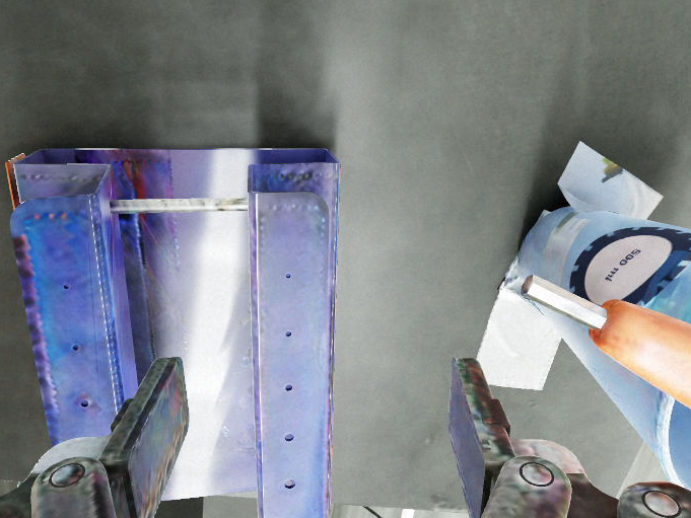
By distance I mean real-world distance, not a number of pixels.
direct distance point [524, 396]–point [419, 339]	79 millimeters
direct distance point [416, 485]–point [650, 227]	201 millimeters
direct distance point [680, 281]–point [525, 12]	139 millimeters
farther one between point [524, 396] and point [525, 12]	point [524, 396]
